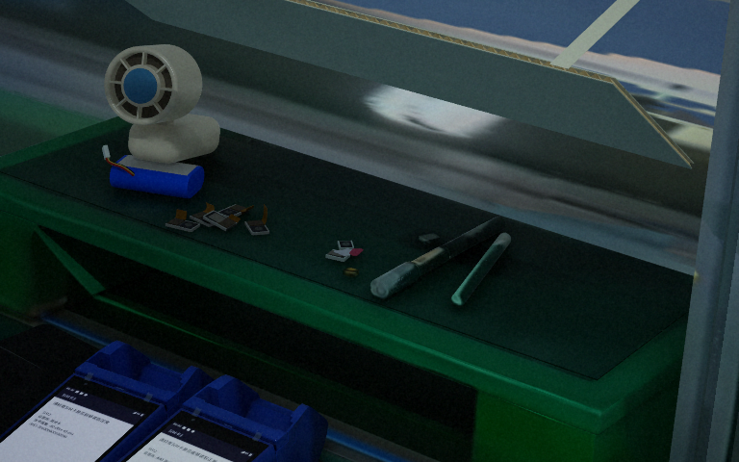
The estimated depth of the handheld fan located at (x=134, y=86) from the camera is 1.38 meters.
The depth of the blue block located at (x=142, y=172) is 1.42 meters.
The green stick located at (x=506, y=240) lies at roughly 1.35 meters from the camera.
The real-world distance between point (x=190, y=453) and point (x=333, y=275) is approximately 0.19 meters.
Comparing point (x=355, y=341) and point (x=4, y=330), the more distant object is point (x=4, y=330).
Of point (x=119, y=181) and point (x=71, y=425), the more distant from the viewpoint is point (x=119, y=181).
